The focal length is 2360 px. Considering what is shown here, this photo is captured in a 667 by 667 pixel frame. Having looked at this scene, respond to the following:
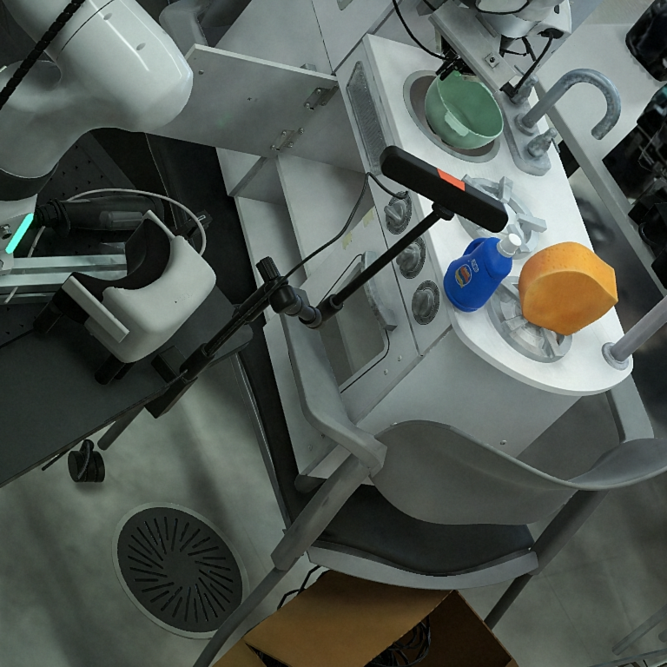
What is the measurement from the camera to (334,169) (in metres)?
3.531

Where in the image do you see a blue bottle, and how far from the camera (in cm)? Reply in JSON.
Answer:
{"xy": [461, 276], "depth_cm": 301.8}

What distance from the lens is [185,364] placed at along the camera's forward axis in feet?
9.357

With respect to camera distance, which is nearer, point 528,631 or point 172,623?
point 172,623

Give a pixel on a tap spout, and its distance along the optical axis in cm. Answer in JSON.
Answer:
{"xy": [604, 128], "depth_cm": 329.0}

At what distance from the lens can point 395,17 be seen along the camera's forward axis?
10.798 ft

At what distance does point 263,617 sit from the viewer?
3.802 metres

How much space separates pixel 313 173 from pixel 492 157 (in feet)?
1.062

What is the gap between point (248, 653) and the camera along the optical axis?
10.809 ft

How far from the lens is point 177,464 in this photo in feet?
12.770

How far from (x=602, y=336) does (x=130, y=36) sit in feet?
3.121

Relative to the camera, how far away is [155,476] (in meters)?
3.849

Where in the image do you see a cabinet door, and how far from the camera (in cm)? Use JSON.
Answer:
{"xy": [224, 93], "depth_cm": 332.2}

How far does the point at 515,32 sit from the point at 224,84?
1.471ft

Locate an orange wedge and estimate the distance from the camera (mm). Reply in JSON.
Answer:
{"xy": [575, 273], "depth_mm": 3004}

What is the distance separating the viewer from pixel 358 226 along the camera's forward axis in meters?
3.255

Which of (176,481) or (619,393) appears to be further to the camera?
(176,481)

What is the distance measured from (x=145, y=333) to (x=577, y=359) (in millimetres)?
671

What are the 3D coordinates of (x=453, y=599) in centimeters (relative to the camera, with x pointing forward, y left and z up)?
(359.0, -18.3, -40.5)

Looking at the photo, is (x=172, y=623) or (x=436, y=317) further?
(x=172, y=623)

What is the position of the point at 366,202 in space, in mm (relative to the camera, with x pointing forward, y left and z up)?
(3527, -49, 195)
